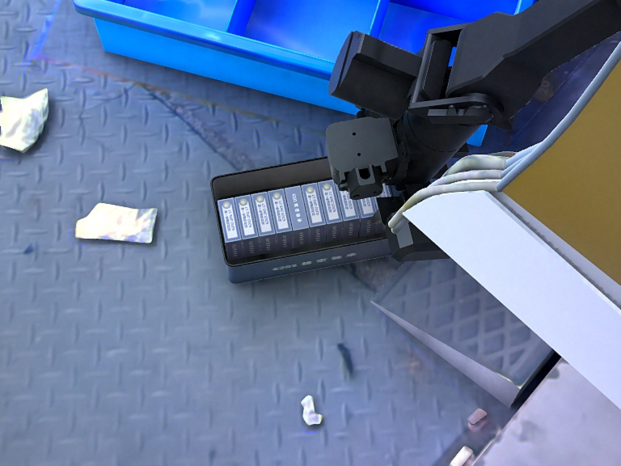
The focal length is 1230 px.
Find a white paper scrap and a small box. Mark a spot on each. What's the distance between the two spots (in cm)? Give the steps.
White paper scrap: pixel (135, 224), depth ≈ 121.7 cm
Small box: pixel (325, 192), depth ≈ 118.0 cm
Offset in the image plane ≈ 19.0 cm
Depth offset = 121.7 - 118.0 = 3.7 cm
Straight-line distance = √(offset in the image plane² + depth offset²) = √(19.0² + 3.7²) = 19.4 cm
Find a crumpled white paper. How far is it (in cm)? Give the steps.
Pixel: (20, 132)
Edge pixels: (24, 97), (24, 152)
Size in the image = 152 - 97 = 55 px
Actual size ≈ 5.9 cm
Depth = focal length × actual size / size in the image = 1230 × 5.9 / 55 = 131.9 cm
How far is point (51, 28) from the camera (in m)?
1.31
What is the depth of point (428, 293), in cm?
117.0
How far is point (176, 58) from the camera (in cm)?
126.5
